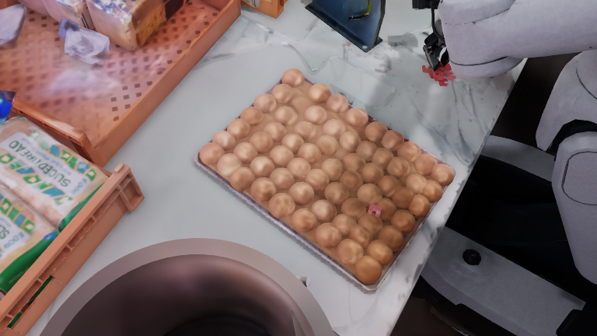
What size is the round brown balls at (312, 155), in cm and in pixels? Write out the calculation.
Real span ≈ 42.1 cm
Opposite edges: (246, 107), (413, 229)
Apparent span = √((413 − 246)² + (229 − 107)²) = 207 px
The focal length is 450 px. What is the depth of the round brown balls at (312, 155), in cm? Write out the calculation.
Depth = focal length × real span / apparent span = 450 × 42.1 / 207 = 91.5 cm
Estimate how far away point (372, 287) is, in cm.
80.2
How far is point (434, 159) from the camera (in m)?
0.93
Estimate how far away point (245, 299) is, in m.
0.65
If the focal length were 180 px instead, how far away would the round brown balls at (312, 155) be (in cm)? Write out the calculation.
Depth = focal length × real span / apparent span = 180 × 42.1 / 207 = 36.6 cm
